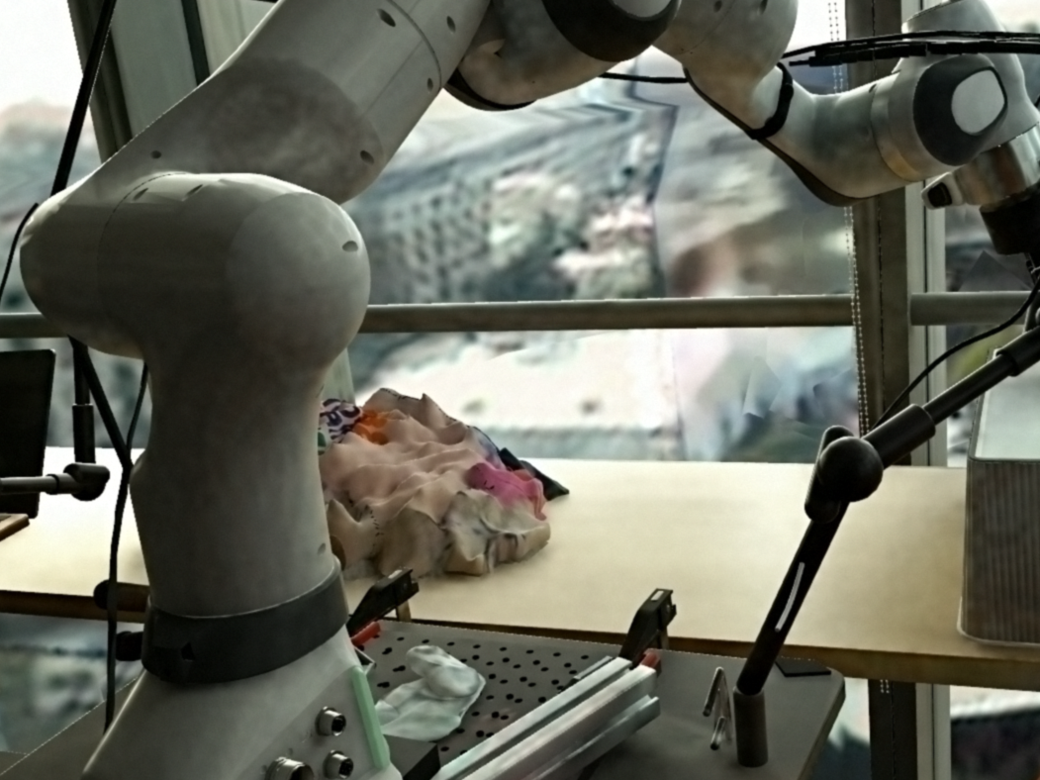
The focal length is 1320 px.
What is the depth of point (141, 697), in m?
0.780
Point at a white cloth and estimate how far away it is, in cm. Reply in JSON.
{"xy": [438, 703], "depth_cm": 103.1}
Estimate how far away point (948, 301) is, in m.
1.517
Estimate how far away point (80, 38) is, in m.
1.749
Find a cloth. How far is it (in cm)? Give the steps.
Position in the image: (448, 521)
Edges: (381, 536), (550, 527)
Apparent size = √((550 - 381)² + (536 - 527)²) = 169 px
Real size ≈ 17.6 cm
Depth = focal length × real size / apparent size = 1320 × 17.6 / 169 = 137.5 cm
